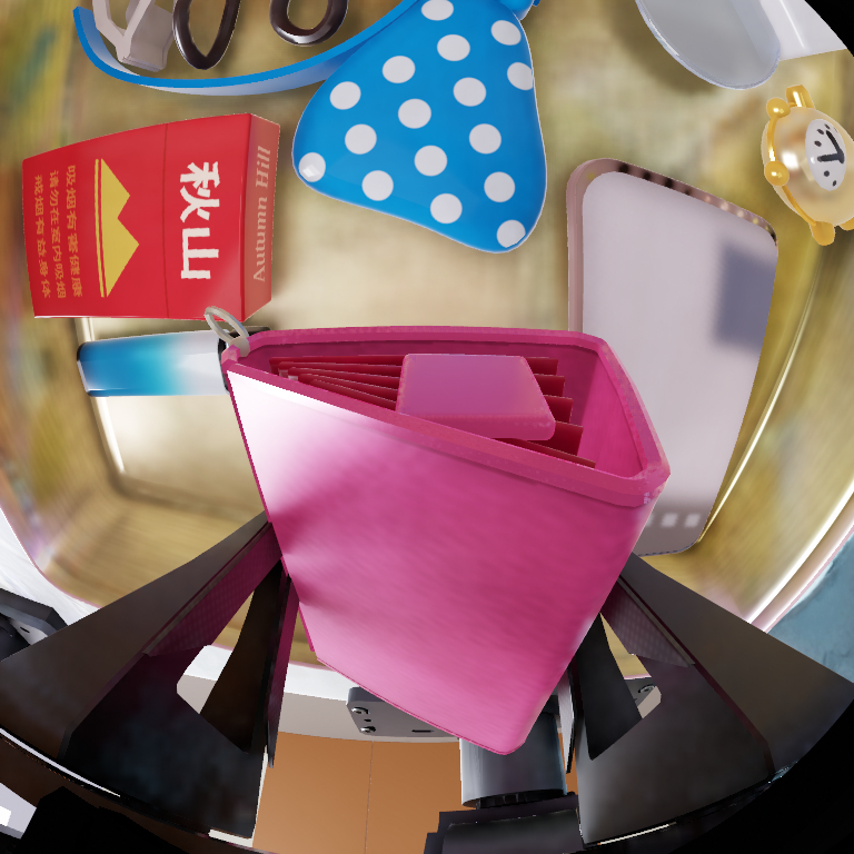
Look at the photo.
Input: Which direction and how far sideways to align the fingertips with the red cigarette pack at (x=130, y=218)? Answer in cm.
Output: 7.9 centimetres left.
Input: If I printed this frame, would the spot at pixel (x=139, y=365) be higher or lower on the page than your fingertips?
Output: Higher.
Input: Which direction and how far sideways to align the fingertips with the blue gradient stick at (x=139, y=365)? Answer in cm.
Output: 9.6 centimetres left.
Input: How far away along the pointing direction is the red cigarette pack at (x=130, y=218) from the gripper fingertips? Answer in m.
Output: 0.030 metres.
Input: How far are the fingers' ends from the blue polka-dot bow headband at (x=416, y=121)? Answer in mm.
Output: 98 millimetres.
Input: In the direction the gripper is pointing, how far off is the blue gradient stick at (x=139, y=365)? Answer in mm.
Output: 40 millimetres.
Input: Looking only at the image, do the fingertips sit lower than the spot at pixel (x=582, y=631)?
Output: No.
